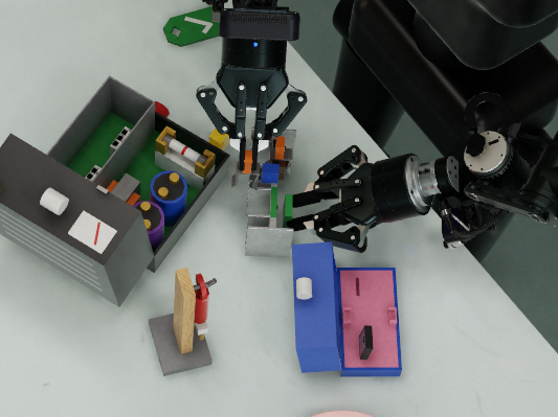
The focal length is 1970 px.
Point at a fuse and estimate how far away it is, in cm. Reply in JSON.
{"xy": [181, 147], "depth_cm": 241.6}
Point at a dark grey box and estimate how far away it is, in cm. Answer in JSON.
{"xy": [123, 187], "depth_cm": 240.3}
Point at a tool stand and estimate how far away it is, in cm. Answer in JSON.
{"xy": [180, 355], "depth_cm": 234.7}
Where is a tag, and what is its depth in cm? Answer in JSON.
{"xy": [197, 21], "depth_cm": 257.2}
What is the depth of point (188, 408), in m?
2.33
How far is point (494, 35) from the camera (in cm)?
229.5
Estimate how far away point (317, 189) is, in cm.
237.4
